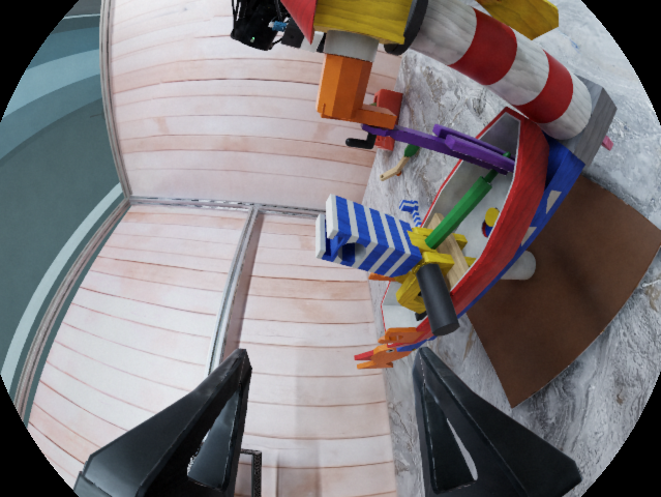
Question: Checking: how far is the dark cylinder at (449,320) from my camera right now?
Answer: Approx. 0.108 meters

Question: Say which is more distant from the camera: the wooden stick at (410,153) or the lighthouse at (498,61).
Answer: The wooden stick

Question: How much distance separates the camera from the orange block at (347,72)?
Answer: Approx. 0.068 meters

Question: If I'm looking through this camera, how far away is the spot at (400,269)?
Answer: Approx. 0.137 meters

Question: How far is the spot at (458,379) from me, looking through this camera?
Answer: Approx. 0.065 meters

Question: Please tell me the depth of the spot at (178,345) as seen from the camera.
Answer: Approx. 0.478 meters

